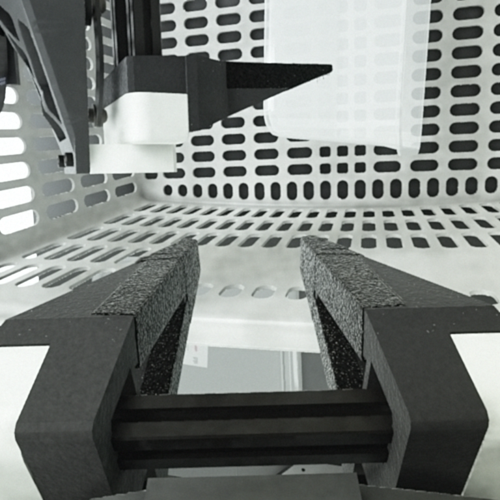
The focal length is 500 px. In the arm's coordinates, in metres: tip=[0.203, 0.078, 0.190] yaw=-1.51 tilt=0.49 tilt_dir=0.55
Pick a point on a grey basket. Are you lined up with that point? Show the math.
Grey basket: at (482, 270)
Going straight down, the gripper lands at: (326, 192)
Error right in the picture ≈ 0.094 m
Error up in the picture ≈ -0.027 m
Picture right, in the arm's axes = (cos(yaw), sin(yaw)) = (cos(-1.51), sin(-1.51)) = (0.061, -0.998)
Picture up, in the arm's axes = (-sin(yaw), cos(yaw)) = (0.998, 0.061)
Move = error right · picture right + error up · picture up = 0.094 · (0.061, -0.998) + (-0.027) · (0.998, 0.061) = (-0.021, -0.095) m
New position = tip + move = (0.203, 0.078) + (-0.021, -0.095) = (0.182, -0.017) m
Length of the move = √((-0.021)² + (-0.095)²) = 0.097 m
Lined up (within 0.02 m)? 0.097 ≥ 0.02, so no
